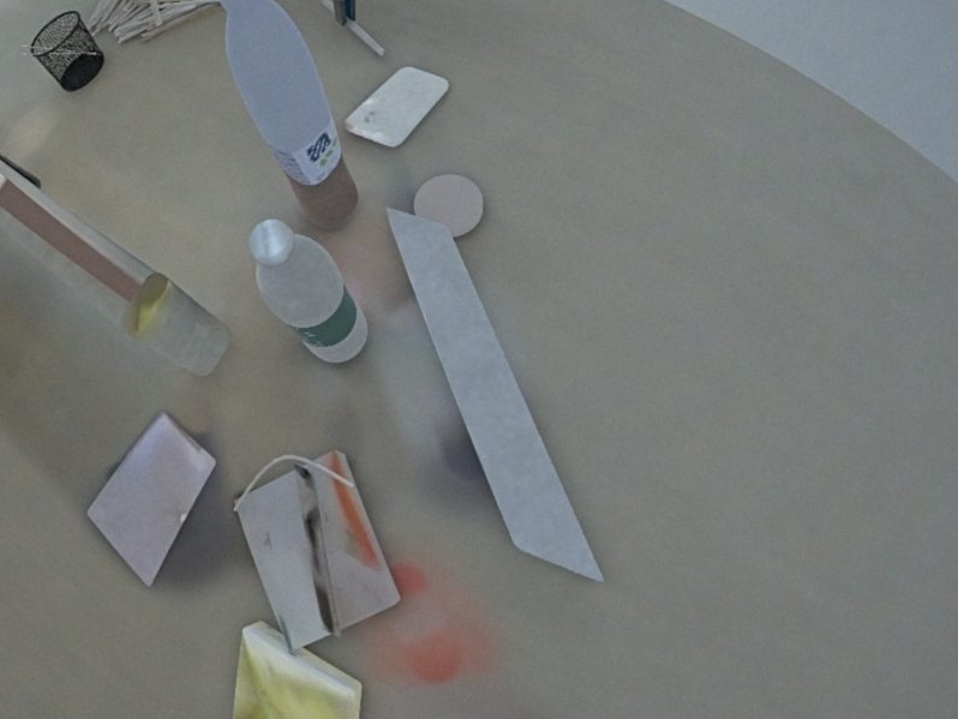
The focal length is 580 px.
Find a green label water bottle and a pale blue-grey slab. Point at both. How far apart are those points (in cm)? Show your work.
Green label water bottle: pixel (329, 310), depth ~ 42.9 cm
Pale blue-grey slab: pixel (549, 523), depth ~ 47.8 cm
Difference across the image ~ 24.5 cm
Depth difference = 47.8 - 42.9 = 4.9 cm
Straight-line distance = sqrt(difference across the image**2 + depth difference**2) = sqrt(24.5**2 + 4.9**2) = 25.0 cm
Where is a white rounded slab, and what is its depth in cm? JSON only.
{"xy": [400, 113], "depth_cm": 61.3}
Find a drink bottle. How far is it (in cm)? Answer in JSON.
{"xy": [269, 73], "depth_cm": 34.8}
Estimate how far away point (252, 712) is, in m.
0.42
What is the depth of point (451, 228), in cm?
57.4
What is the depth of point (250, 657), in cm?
43.6
